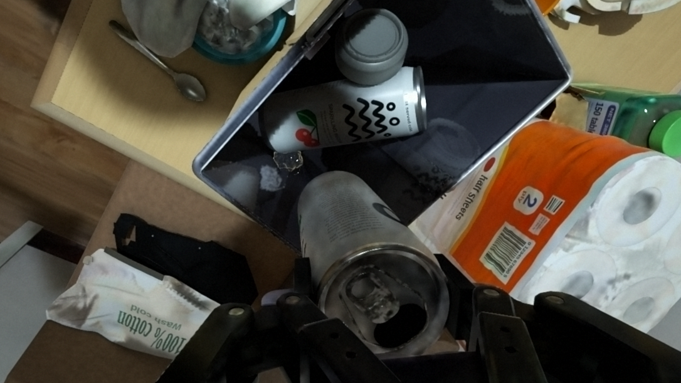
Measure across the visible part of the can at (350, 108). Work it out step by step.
Physical span ≈ 14.8 cm
Edge pixels: (258, 122), (425, 98)
Span in pixels = sqrt((425 - 258)^2 + (122 - 98)^2) = 169 px
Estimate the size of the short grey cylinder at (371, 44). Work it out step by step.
Physical span ≈ 5.8 cm
Edge pixels: (371, 7), (371, 84)
Span in pixels = 84 - 7 = 77 px
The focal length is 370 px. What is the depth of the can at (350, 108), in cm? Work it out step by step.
Distance from the camera = focal length * physical span / span in pixels = 370 * 14.8 / 169 = 32.4 cm
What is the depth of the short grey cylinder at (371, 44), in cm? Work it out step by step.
Distance from the camera = focal length * physical span / span in pixels = 370 * 5.8 / 77 = 27.9 cm
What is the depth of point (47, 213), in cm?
136.2
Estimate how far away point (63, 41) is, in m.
0.490
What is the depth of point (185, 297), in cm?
89.9
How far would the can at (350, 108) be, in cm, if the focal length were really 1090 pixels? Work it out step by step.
Distance from the camera = focal length * physical span / span in pixels = 1090 * 14.8 / 169 = 95.5 cm
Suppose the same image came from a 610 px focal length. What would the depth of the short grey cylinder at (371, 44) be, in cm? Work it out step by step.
Distance from the camera = focal length * physical span / span in pixels = 610 * 5.8 / 77 = 45.9 cm
